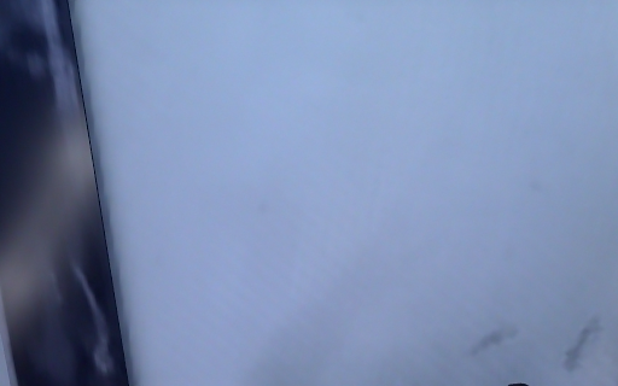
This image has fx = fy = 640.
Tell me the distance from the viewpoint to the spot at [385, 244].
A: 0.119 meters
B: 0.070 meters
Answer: A
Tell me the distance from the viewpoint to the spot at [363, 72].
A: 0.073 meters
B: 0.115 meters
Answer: B
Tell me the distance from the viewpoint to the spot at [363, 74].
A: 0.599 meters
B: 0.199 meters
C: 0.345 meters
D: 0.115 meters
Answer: D
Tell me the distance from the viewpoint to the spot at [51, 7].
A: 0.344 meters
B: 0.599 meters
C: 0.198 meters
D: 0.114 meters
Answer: D
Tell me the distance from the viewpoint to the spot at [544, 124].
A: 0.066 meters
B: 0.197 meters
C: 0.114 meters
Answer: C
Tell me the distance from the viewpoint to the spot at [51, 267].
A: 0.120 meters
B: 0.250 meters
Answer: A
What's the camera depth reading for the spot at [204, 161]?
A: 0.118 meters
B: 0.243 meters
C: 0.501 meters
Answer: A
